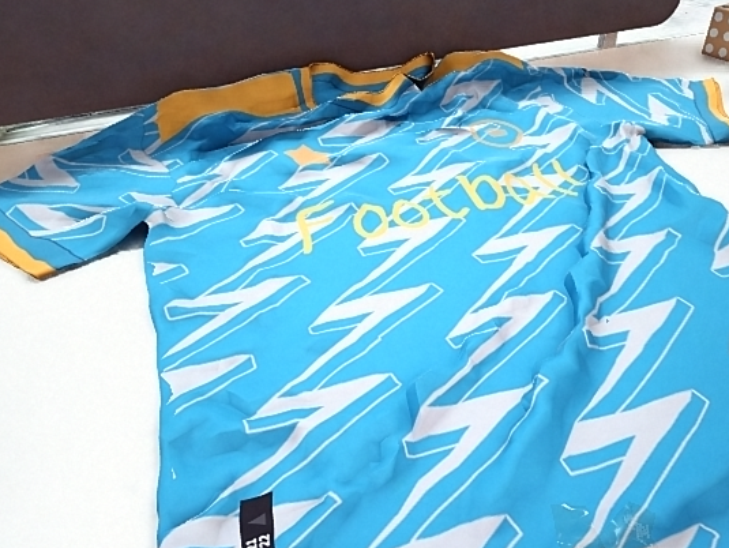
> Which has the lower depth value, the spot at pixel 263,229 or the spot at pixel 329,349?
The spot at pixel 329,349
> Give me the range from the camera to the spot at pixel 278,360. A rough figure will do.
0.40m
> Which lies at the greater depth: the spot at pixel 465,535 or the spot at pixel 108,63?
The spot at pixel 108,63
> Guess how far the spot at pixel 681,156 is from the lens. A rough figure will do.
0.60m
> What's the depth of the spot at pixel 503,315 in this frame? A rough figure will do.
0.42m
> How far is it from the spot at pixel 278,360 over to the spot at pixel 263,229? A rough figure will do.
0.15m
